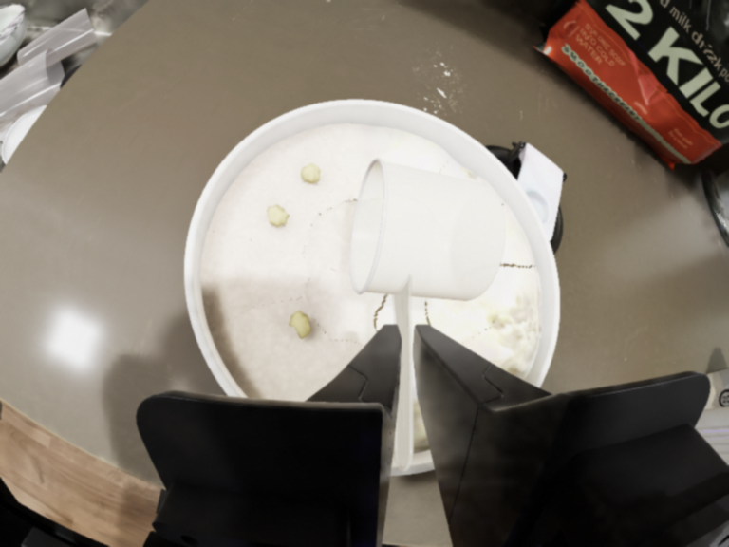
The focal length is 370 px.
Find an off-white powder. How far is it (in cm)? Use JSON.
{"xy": [236, 283], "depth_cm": 13.5}
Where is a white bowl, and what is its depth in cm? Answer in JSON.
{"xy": [236, 164], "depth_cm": 14.1}
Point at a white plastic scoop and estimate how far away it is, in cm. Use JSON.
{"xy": [440, 231], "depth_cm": 10.7}
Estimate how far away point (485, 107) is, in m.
0.289
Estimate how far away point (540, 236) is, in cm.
16.9
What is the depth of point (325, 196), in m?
0.157
